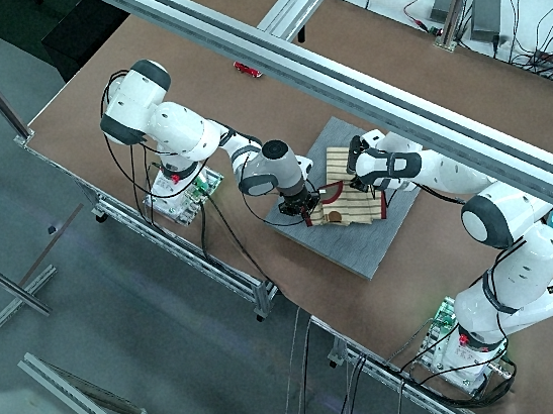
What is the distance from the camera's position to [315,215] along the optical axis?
6.030 ft

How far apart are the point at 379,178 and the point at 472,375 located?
615mm

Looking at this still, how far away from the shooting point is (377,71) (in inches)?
86.12

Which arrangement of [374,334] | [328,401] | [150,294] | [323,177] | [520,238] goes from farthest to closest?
[150,294] > [328,401] > [323,177] > [374,334] > [520,238]

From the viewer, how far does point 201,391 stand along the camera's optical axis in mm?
2445

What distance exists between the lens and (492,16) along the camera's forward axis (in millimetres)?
2200

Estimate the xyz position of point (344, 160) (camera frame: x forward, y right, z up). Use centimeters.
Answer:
(191.1, 22.2, 15.6)

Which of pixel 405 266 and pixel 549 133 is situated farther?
pixel 549 133

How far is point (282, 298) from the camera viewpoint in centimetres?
259.8

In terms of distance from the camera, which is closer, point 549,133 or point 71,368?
point 549,133

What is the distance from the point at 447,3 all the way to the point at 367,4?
306mm

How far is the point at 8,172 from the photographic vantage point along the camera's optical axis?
2953 millimetres

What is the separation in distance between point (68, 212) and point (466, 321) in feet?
6.812

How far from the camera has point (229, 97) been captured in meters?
2.172

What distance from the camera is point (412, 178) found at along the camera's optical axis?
4.545 ft

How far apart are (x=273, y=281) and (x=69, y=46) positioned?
1665 mm

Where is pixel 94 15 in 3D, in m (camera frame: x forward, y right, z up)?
(2.798, -0.909, 0.957)

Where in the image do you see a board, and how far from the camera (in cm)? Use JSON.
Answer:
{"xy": [357, 252], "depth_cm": 178.6}
